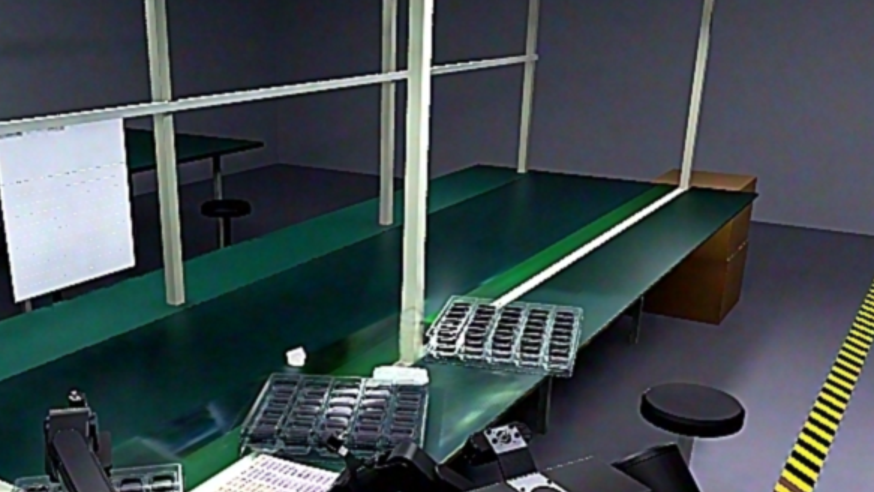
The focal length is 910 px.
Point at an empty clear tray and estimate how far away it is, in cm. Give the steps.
Pixel: (288, 422)
Opposite edges: (253, 405), (425, 415)
Apparent size = √((425 - 253)² + (415 - 405)²) = 172 px
Physical size ≈ 37.6 cm
Distance = focal length × physical size / apparent size = 910 × 37.6 / 172 = 198.9 cm
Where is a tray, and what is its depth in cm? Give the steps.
Pixel: (537, 366)
Opposite edges: (425, 355), (570, 372)
Apparent size = √((570 - 425)² + (372 - 355)²) = 146 px
Physical size ≈ 37.3 cm
Distance = focal length × physical size / apparent size = 910 × 37.3 / 146 = 232.5 cm
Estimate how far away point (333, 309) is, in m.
2.79
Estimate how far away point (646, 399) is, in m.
2.78
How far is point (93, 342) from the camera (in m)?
2.53
